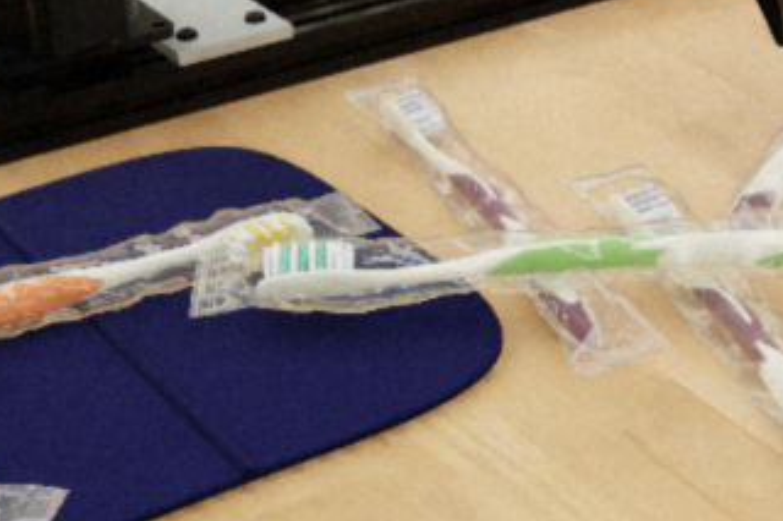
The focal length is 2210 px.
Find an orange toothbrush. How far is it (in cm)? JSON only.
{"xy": [67, 297], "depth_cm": 63.3}
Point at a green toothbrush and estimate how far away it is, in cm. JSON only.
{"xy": [307, 275], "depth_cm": 62.4}
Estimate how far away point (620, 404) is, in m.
0.604
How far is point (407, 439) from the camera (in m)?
0.589
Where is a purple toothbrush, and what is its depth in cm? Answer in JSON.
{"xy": [473, 179], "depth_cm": 69.8}
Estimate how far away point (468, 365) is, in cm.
61.6
